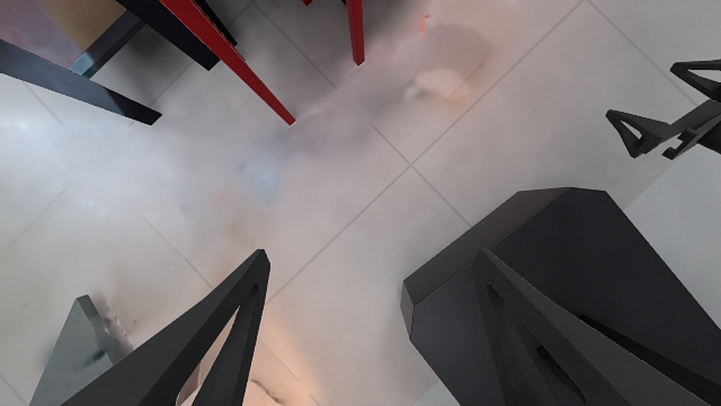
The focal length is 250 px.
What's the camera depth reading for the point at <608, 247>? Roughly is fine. The point at <608, 247> lies at roughly 24 inches from the camera.
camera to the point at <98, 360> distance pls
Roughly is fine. The z-distance from the camera to the point at <98, 360> is 33 inches.
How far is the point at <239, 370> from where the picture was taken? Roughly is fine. The point at <239, 370> appears at a camera distance of 4 inches.
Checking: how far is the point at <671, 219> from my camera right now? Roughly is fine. From where the picture was taken, the point at <671, 219> is about 33 inches away.
